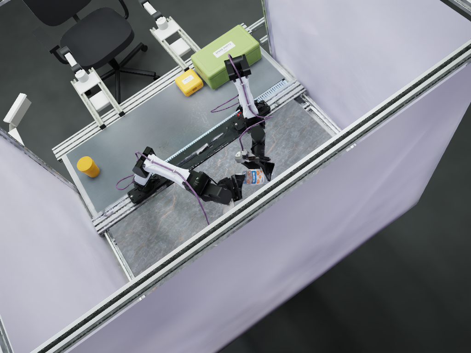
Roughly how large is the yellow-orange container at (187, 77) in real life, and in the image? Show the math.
Actual span ≈ 11.7 cm
Edges: (179, 88), (198, 76)
Apparent span = sqrt((198 - 179)^2 + (88 - 76)^2) = 22 px
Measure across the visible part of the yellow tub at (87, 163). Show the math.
Actual span ≈ 11.7 cm
Edges: (80, 159), (96, 176)
Apparent span = sqrt((96 - 80)^2 + (176 - 159)^2) = 23 px
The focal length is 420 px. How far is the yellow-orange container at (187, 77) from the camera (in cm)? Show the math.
Depth = focal length * actual span / apparent span = 420 * 11.7 / 22 = 223.4 cm
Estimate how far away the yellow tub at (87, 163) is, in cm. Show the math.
Depth = focal length * actual span / apparent span = 420 * 11.7 / 23 = 213.7 cm
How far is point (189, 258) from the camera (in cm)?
84.0
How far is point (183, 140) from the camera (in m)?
2.101
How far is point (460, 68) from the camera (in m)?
1.083
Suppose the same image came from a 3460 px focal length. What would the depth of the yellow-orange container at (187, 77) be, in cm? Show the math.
Depth = focal length * actual span / apparent span = 3460 * 11.7 / 22 = 1840.1 cm
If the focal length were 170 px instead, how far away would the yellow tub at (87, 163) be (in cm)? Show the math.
Depth = focal length * actual span / apparent span = 170 * 11.7 / 23 = 86.5 cm
